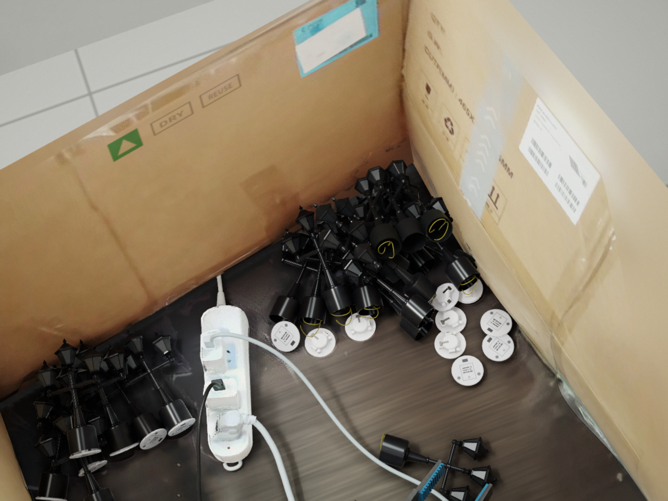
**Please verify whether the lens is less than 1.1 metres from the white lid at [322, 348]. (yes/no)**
no

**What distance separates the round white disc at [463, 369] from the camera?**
1.35 metres

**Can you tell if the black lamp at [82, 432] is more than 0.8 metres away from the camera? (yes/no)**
yes

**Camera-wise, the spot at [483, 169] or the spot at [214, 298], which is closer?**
the spot at [483, 169]

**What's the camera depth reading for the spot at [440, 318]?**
1.38 metres

